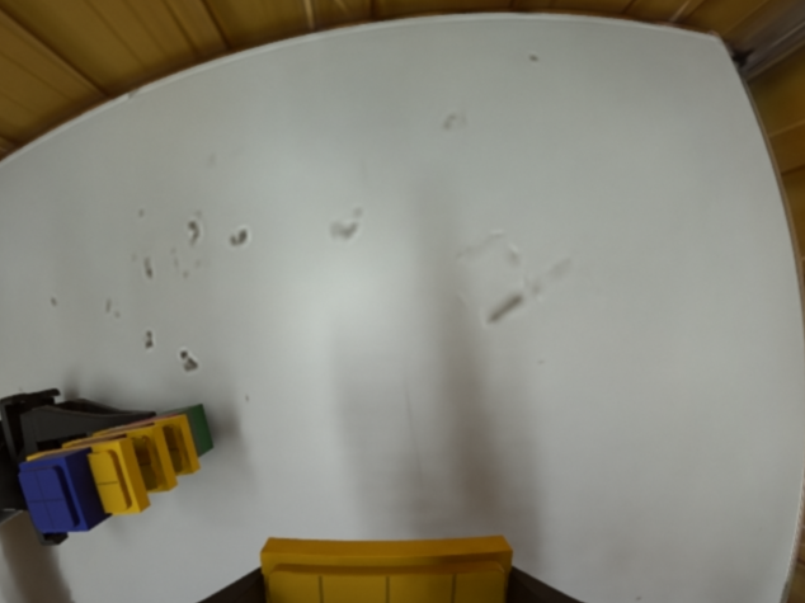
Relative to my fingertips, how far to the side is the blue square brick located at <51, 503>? 13.3 cm to the left
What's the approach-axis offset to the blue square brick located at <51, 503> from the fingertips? 2.5 cm
